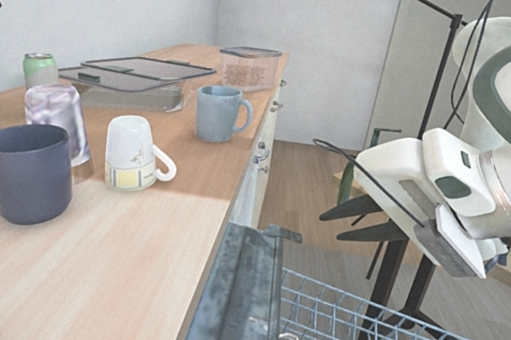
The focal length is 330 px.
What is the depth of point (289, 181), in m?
2.434
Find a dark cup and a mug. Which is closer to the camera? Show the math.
Dark cup: at (44, 166), depth ≈ 35.0 cm
Mug: at (212, 103), depth ≈ 59.5 cm
Compare the depths: 35.0 < 59.5
Closer to the camera: dark cup
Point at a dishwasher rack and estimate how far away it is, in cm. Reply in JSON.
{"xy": [349, 324], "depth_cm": 54.3}
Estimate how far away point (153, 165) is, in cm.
47.0
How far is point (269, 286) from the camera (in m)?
0.410
